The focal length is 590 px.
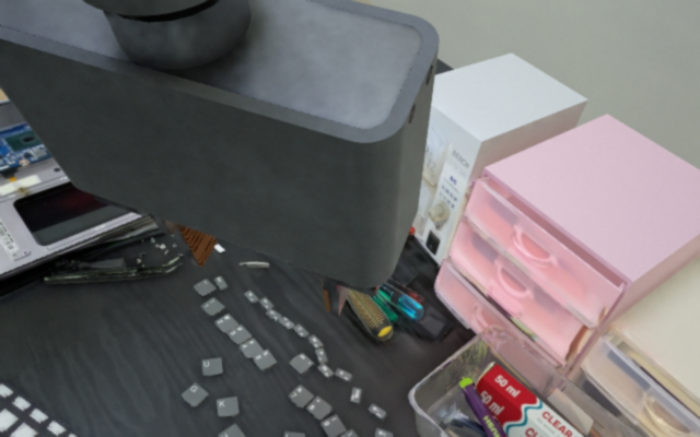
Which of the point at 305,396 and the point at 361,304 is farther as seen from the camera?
the point at 361,304

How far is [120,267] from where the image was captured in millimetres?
525

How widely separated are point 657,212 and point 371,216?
369 millimetres

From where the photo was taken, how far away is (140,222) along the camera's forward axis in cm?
55.0

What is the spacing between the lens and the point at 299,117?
0.14m

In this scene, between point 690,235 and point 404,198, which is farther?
point 690,235

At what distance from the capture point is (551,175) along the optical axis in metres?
0.47

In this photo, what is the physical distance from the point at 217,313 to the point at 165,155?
34.3cm

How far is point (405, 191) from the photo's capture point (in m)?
0.18

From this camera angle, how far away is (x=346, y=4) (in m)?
0.17

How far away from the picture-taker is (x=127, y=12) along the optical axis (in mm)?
133

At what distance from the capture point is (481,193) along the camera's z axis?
0.47 m

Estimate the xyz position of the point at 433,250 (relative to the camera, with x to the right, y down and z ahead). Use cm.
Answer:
(8.2, 3.2, 58.5)

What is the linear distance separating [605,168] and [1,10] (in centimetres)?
44.7

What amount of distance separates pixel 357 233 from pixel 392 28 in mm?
59

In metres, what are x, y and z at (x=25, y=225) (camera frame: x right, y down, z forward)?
(-0.287, 0.006, 0.525)

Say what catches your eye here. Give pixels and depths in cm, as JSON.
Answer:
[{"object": "grey keycap", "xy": [317, 408], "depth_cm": 45.3}, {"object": "dark bent-tip tweezers", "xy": [74, 276], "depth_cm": 50.6}, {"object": "purple toothbrush", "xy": [488, 423], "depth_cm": 44.3}]

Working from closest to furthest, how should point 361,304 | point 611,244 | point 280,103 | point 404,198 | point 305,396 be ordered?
point 280,103 < point 404,198 < point 611,244 < point 305,396 < point 361,304
